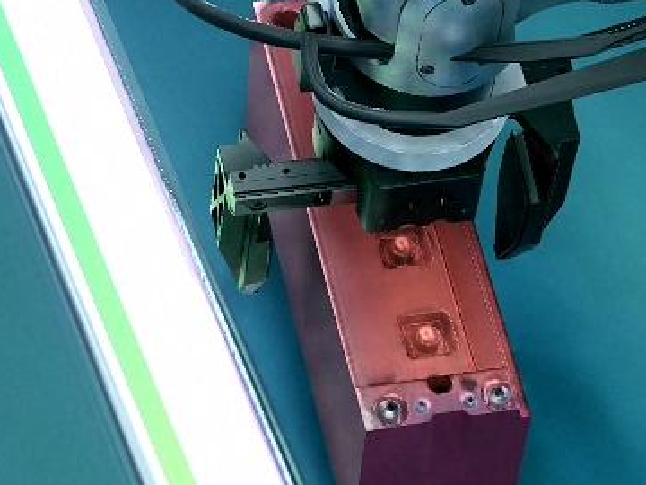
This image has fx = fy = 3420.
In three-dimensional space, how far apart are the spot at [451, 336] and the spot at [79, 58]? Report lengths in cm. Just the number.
21
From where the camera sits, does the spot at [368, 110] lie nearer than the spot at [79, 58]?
yes
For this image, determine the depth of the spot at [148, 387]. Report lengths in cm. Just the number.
115
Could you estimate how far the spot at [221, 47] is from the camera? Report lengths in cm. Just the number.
124
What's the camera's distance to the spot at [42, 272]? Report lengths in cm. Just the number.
118
